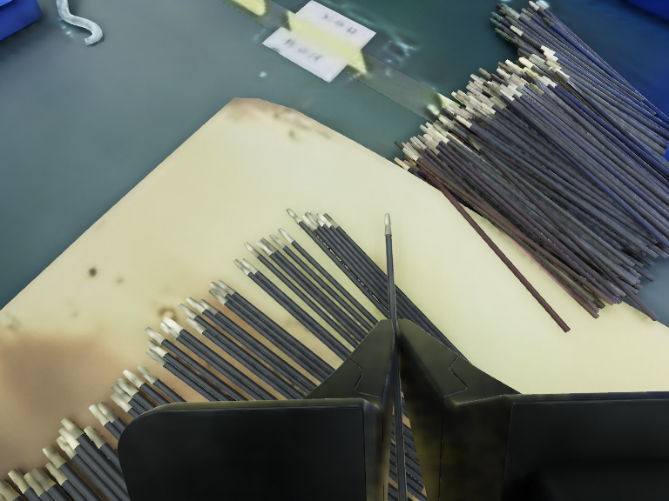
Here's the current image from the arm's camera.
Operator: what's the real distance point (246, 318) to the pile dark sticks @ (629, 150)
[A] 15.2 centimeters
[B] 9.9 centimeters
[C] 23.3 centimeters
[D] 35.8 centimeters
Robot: C
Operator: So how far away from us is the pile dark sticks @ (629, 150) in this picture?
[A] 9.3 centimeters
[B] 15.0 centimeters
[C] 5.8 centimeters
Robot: B
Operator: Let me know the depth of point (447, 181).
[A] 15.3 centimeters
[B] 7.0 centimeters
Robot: A
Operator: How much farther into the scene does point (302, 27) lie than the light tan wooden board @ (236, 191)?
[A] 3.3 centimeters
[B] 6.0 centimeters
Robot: B
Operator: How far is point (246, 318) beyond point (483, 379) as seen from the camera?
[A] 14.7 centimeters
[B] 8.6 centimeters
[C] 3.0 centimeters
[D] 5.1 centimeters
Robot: B
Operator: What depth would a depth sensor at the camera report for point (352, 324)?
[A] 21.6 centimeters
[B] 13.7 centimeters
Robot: B
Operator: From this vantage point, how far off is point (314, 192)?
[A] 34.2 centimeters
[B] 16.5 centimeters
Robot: B
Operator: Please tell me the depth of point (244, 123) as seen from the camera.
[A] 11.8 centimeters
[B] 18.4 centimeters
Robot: B
